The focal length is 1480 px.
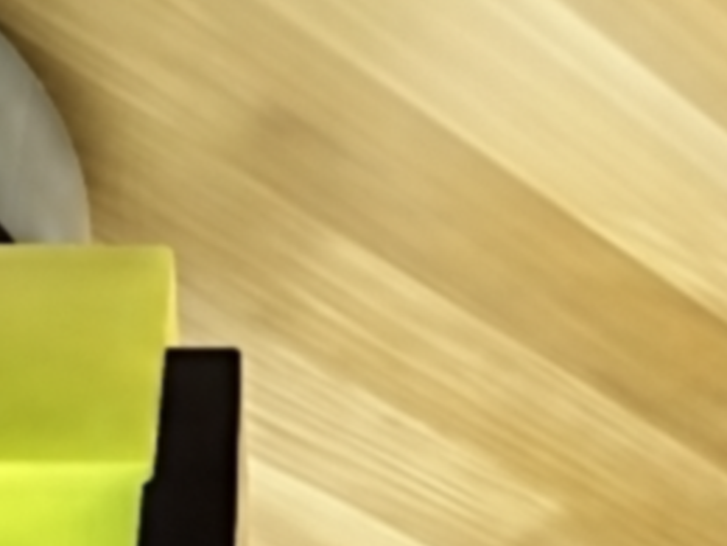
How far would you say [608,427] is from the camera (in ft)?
0.91

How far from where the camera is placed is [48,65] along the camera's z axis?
222mm

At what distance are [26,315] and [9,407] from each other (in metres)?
0.01

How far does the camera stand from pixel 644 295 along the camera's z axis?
10.08 inches

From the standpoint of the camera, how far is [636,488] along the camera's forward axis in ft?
0.95

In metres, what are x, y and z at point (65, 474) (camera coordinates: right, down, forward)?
(-0.022, 0.015, 0.108)

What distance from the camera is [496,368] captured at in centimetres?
26.7

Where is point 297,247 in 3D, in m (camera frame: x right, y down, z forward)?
(-0.011, -0.004, 0.247)

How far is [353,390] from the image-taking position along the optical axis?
27.1cm

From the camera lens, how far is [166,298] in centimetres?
12.2

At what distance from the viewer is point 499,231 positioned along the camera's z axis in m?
0.25

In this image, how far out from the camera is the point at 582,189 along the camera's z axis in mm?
240

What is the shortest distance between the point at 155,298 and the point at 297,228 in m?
0.12

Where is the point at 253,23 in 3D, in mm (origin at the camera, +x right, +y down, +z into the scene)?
(-16, -36, 218)
